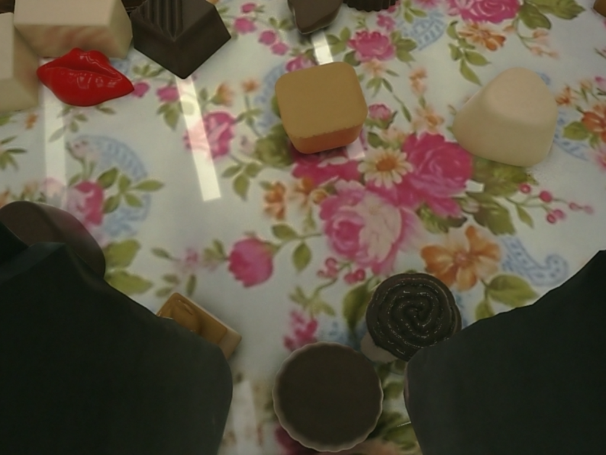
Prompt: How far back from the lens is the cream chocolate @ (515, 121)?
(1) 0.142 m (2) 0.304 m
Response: 1

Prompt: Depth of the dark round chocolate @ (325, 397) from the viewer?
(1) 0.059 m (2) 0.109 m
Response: 2

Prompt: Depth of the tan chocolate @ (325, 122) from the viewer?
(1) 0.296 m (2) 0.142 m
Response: 2

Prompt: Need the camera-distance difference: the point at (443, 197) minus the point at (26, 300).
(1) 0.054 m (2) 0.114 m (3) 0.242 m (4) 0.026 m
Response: 2

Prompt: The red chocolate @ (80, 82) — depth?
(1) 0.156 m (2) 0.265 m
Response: 1

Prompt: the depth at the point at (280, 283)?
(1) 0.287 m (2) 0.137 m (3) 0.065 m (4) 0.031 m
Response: 2

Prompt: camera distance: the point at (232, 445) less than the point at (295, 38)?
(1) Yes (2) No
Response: 1

